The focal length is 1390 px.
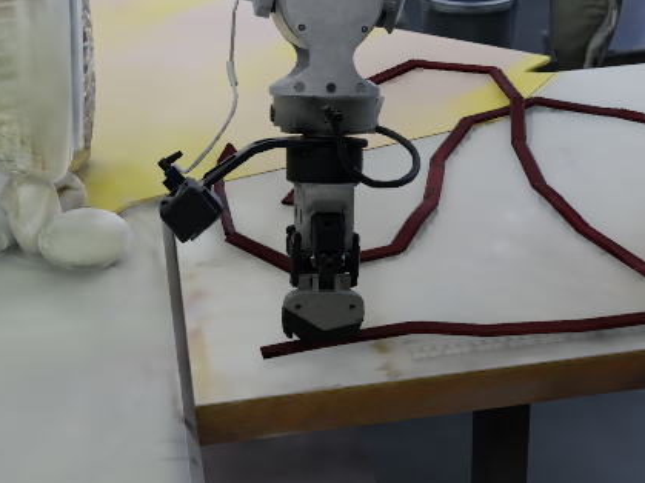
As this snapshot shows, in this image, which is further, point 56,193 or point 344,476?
point 344,476

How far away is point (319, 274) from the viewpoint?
3.301 ft

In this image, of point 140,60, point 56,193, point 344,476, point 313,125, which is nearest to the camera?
point 313,125

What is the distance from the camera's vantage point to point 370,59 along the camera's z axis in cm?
157.4

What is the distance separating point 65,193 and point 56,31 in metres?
0.176

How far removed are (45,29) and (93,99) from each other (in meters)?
0.085

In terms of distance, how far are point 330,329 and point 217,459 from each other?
401 mm

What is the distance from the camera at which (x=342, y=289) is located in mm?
1024

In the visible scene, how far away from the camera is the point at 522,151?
1350mm

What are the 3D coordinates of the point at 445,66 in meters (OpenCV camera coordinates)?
(0.137, -0.194, 1.537)

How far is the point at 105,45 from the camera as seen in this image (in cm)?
163.6

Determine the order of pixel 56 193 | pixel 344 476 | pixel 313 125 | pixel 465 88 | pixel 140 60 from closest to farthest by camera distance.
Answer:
1. pixel 313 125
2. pixel 56 193
3. pixel 344 476
4. pixel 465 88
5. pixel 140 60

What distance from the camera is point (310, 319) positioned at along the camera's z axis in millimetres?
1027

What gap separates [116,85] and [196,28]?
7.10 inches

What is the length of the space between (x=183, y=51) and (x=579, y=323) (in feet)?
2.318

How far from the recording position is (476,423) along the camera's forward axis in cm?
144.5

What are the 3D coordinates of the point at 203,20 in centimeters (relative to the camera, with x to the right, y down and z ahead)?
(-14.4, -26.9, 169.5)

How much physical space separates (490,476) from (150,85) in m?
0.559

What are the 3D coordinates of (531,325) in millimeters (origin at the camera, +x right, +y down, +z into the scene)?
(162, 65, 1071)

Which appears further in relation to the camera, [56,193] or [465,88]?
[465,88]

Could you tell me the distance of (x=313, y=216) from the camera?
39.70 inches

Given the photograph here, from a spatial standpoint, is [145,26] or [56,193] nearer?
[56,193]

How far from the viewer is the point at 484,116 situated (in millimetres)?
1421
